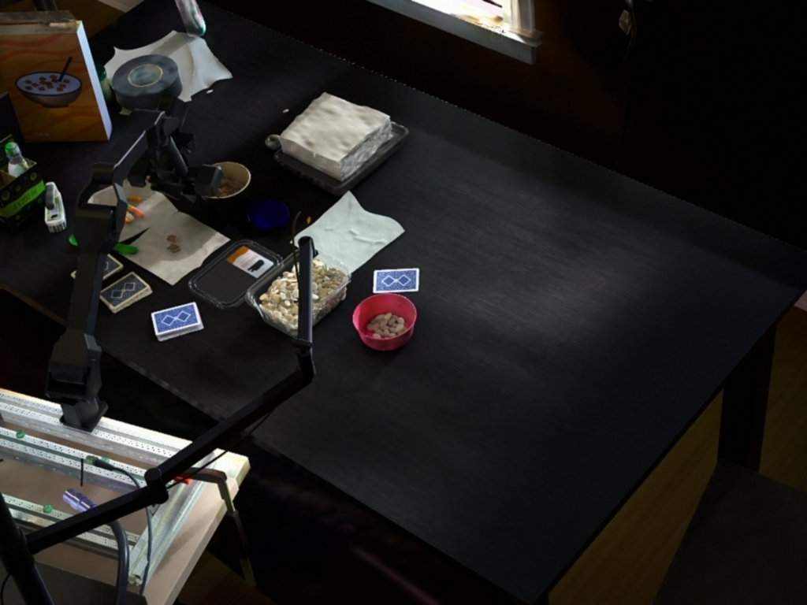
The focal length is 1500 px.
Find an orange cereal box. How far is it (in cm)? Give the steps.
Position in the image: (61, 91)
Opposite edges: (8, 89), (94, 64)
Span in pixels = sqrt((94 - 8)**2 + (89 - 64)**2) = 90 px
Real span ~ 20.0 cm
Depth = focal length * real span / span in pixels = 1500 * 20.0 / 90 = 333.3 cm
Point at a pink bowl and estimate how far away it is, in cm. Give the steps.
Position in the image: (376, 301)
Opposite edges: (353, 321), (414, 321)
Span in pixels = 414 - 353 = 61 px
Real span ~ 11.6 cm
Depth = focal length * real span / span in pixels = 1500 * 11.6 / 61 = 285.2 cm
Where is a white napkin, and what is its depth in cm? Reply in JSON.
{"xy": [189, 235], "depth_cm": 307.4}
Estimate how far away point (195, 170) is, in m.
2.966
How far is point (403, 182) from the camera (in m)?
3.133
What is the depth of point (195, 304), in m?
2.922
